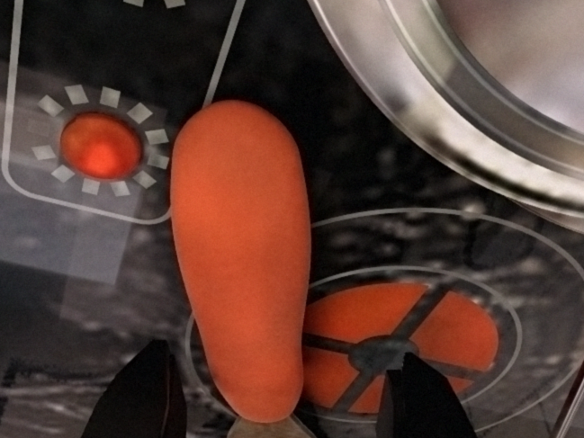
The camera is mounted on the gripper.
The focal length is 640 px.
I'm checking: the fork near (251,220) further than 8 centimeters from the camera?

yes

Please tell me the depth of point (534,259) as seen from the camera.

Depth: 12 centimeters.

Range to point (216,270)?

Depth: 10 centimeters.

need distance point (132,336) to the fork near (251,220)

About 6 centimeters, straight-line.

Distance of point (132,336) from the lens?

It's roughly 14 centimeters from the lens.

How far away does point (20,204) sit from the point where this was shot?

Around 11 centimeters.

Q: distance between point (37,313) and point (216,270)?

The distance is about 5 centimeters.

